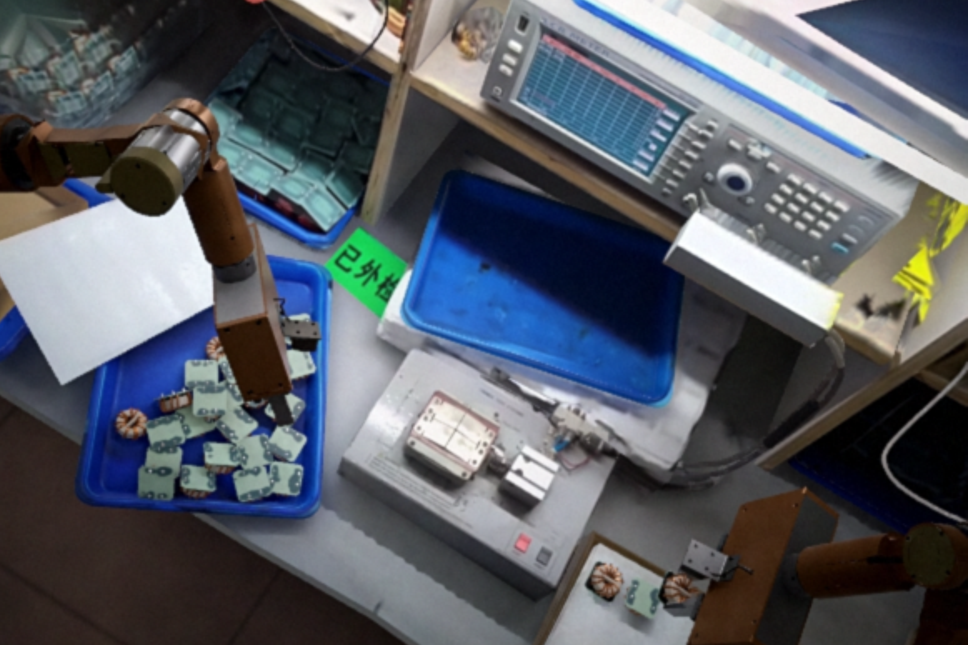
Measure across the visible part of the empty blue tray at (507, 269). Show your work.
Physical span ≈ 33.8 cm
Endpoints: (421, 243), (679, 329)
Span in pixels = √((679 - 421)² + (329 - 243)²) = 272 px
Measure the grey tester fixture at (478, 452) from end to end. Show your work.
Physical span ≈ 27.4 cm
Endpoints: (383, 390), (587, 523)
Span in pixels = √((587 - 383)² + (523 - 390)²) = 244 px
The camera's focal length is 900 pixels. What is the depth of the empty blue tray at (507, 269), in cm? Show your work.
Depth = focal length · physical span / span in pixels = 900 · 33.8 / 272 = 111.8 cm
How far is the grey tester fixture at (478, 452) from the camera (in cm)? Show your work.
Depth = focal length · physical span / span in pixels = 900 · 27.4 / 244 = 101.1 cm
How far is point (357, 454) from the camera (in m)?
0.981
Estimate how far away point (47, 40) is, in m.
1.095
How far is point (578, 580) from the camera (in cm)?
98.5
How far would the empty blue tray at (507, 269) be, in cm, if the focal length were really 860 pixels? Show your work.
Depth = focal length · physical span / span in pixels = 860 · 33.8 / 272 = 106.9 cm
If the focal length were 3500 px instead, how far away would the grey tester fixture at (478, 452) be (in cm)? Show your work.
Depth = focal length · physical span / span in pixels = 3500 · 27.4 / 244 = 393.0 cm
